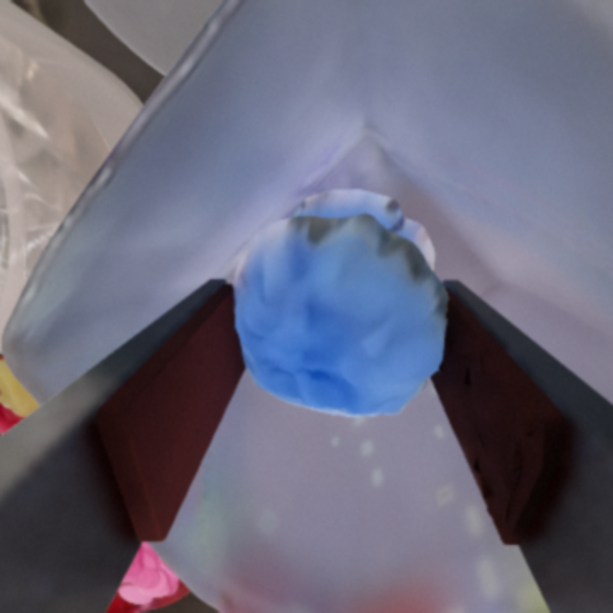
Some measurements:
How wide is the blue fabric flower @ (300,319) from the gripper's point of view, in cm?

4.3

